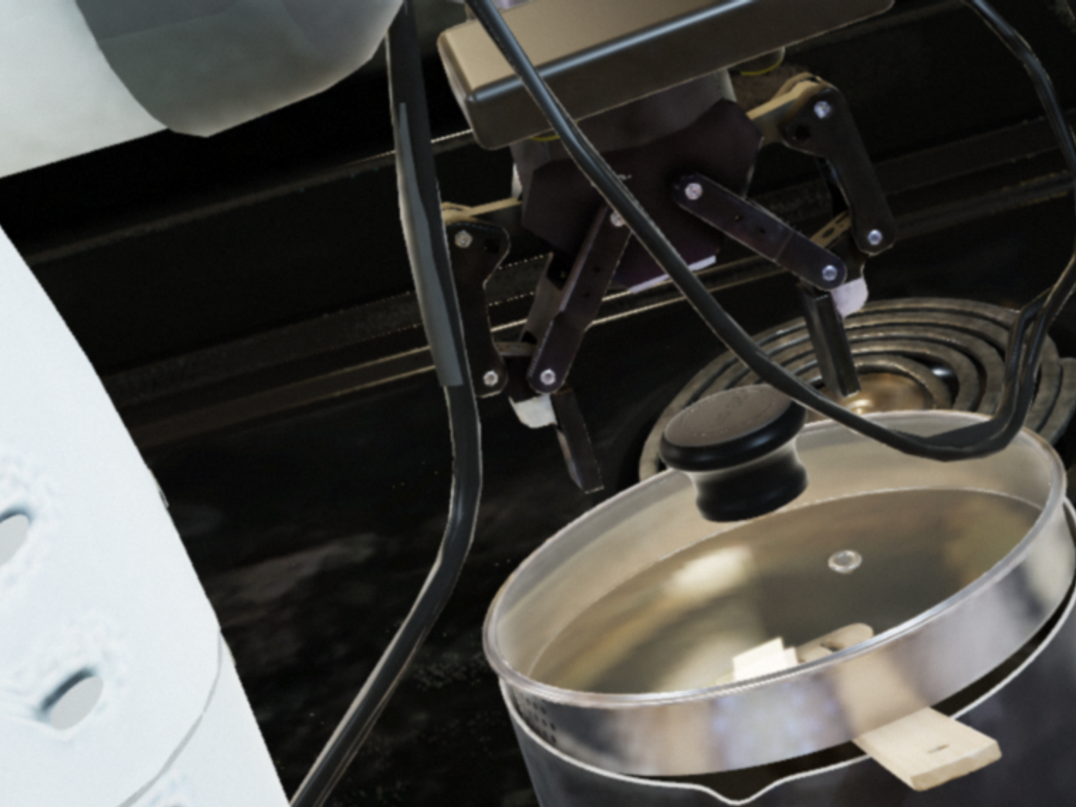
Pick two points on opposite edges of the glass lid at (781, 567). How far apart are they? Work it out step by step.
Actual size ≈ 20.2 cm
Edges: (509, 685), (1054, 450)
Size in pixels = sqrt((1054 - 509)^2 + (685 - 450)^2) = 594 px
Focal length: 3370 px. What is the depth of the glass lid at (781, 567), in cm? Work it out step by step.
Distance = focal length * actual size / size in pixels = 3370 * 20.2 / 594 = 114.6 cm
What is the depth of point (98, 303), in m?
1.592
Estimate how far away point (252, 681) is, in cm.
139.2
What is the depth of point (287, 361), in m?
1.598
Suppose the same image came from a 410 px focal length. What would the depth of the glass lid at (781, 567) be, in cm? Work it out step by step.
Distance = focal length * actual size / size in pixels = 410 * 20.2 / 594 = 13.9 cm
